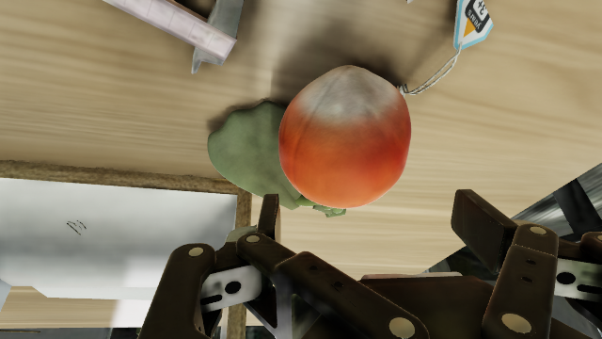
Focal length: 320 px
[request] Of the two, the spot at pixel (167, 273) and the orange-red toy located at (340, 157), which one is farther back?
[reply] The orange-red toy located at (340, 157).
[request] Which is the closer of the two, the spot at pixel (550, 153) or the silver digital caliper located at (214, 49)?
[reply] The silver digital caliper located at (214, 49).
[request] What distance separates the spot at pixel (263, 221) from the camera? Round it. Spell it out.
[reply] Thirteen centimetres.
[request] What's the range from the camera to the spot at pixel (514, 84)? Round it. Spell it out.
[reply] Twenty-one centimetres.
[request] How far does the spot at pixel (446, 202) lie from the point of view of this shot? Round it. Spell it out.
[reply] Thirty-four centimetres.
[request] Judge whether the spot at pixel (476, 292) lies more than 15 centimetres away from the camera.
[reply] No.
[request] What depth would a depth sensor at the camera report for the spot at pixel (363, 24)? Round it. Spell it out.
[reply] Seventeen centimetres.
